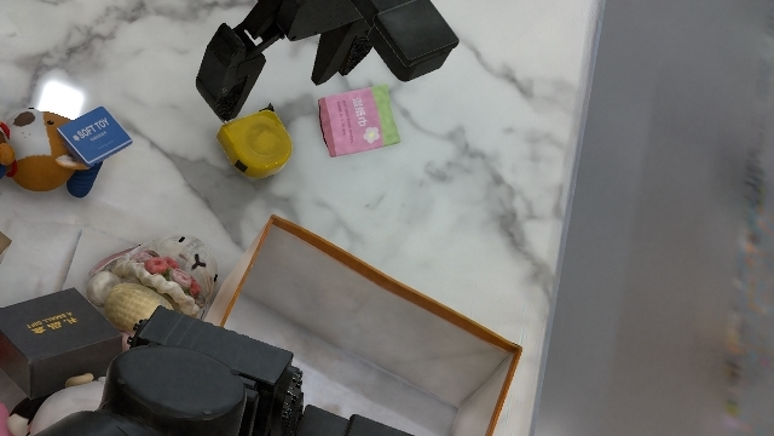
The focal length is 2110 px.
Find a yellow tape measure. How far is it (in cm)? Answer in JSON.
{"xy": [267, 139], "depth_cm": 167.2}
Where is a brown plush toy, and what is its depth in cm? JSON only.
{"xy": [74, 147], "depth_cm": 155.6}
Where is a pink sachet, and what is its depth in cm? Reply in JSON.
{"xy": [351, 127], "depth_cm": 172.8}
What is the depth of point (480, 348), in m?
1.566
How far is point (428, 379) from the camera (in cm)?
162.0
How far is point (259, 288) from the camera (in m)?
1.601
